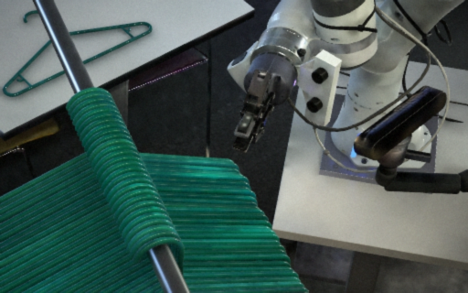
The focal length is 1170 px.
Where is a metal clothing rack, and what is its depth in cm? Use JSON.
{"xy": [67, 52], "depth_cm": 147.6}
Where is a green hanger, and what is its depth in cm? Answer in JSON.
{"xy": [19, 189], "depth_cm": 149.3}
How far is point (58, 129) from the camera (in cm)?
301.8
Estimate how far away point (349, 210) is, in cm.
248.3
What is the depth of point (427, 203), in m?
2.511
